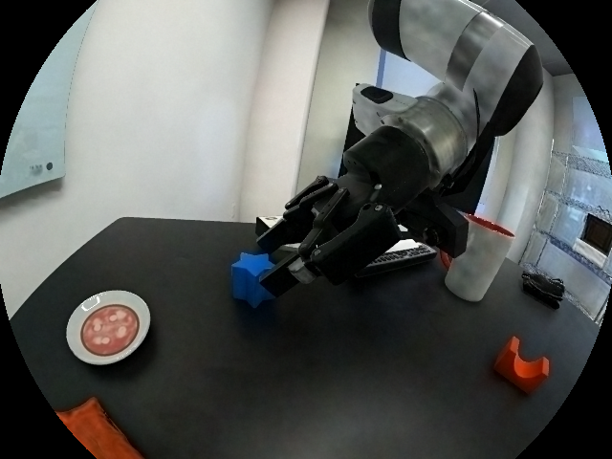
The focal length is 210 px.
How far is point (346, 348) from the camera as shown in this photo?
16.3 cm

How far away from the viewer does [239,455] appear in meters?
0.067

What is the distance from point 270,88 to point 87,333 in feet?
6.584

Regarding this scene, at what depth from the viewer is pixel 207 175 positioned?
1.286 meters

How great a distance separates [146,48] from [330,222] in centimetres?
99.6

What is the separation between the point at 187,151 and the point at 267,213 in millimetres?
1081

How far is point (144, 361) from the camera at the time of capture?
10.6 cm

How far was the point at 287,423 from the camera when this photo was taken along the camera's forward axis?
9.5cm

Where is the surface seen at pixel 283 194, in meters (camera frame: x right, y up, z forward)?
(-0.205, 0.318, 1.924)

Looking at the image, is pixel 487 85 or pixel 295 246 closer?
pixel 487 85

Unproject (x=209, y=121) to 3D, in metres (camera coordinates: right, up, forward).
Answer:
(-0.598, 0.669, 1.124)

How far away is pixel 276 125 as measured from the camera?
1.709 meters

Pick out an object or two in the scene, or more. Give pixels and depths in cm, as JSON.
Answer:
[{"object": "small dish", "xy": [120, 330], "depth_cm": 11.7}, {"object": "black cloth bag", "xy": [531, 285], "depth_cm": 25.1}, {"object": "orange block", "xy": [505, 364], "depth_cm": 11.2}]

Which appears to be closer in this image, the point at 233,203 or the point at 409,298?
the point at 409,298

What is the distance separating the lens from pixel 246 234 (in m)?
0.353

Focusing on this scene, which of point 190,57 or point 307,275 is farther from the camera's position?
point 190,57

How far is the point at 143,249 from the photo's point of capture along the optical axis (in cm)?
24.7

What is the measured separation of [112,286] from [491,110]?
1.318 feet
